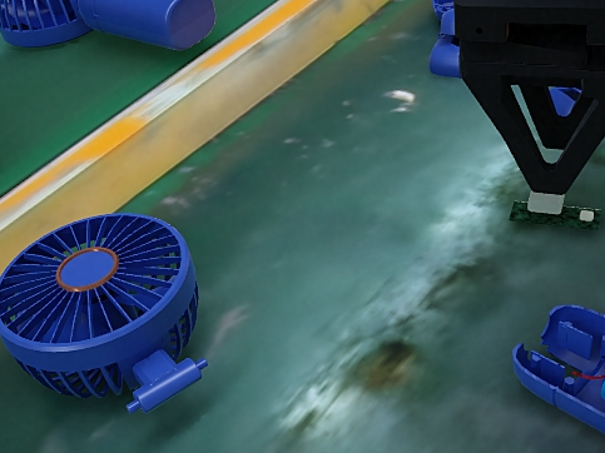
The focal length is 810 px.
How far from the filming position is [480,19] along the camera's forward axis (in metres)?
0.29

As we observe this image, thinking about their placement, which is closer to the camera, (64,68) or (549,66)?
(549,66)

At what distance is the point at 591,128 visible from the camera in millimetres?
321

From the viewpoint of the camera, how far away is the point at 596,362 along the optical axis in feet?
1.04

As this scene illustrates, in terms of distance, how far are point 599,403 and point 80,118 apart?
32.5 cm

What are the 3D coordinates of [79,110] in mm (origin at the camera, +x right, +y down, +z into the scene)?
(-134, -70, 487)

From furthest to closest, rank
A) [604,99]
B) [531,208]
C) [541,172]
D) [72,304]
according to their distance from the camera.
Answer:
[531,208] > [541,172] > [72,304] > [604,99]

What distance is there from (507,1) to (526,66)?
0.03 metres

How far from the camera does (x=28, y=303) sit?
0.33 metres

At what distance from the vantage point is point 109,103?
48.8cm

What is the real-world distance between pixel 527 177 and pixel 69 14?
1.252 feet

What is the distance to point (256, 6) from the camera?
0.56 m

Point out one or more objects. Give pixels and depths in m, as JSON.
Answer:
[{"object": "green circuit board", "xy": [553, 210], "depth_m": 0.383}, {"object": "finished blue fan", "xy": [187, 14], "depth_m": 0.495}]

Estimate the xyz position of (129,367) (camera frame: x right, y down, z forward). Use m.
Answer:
(-0.068, 0.056, 0.320)

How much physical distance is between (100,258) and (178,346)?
5.0 cm

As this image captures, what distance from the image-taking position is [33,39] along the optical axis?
0.56 m

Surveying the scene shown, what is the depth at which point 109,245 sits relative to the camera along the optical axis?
35.0 centimetres

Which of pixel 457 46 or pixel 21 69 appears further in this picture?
pixel 21 69
